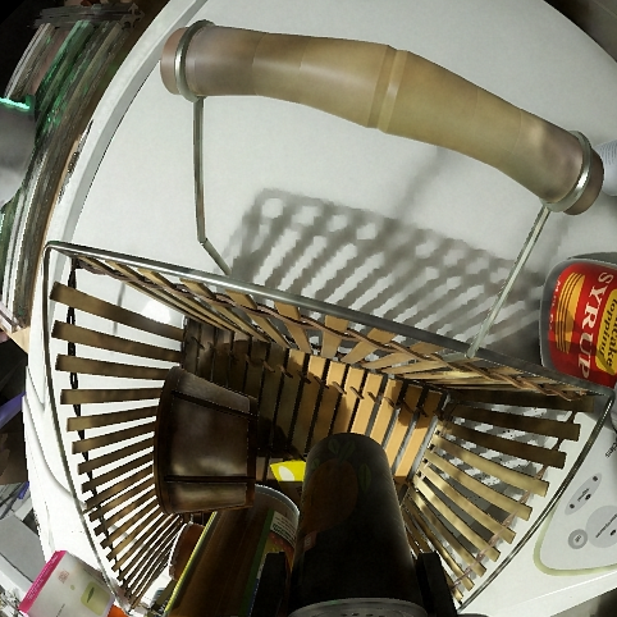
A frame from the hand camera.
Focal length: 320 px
**quick q: the basket @ (188, 56) farther from cam than the black small can @ (346, 531)? Yes or no?**
No

**What's the camera depth reading for pixel (240, 195)? In centimeters, please. A rough figure will do. Leave out the unit.**
19

**Could you check if the dark brown container @ (186, 460) is closer to the camera than 17 centimeters? Yes or no?**
Yes

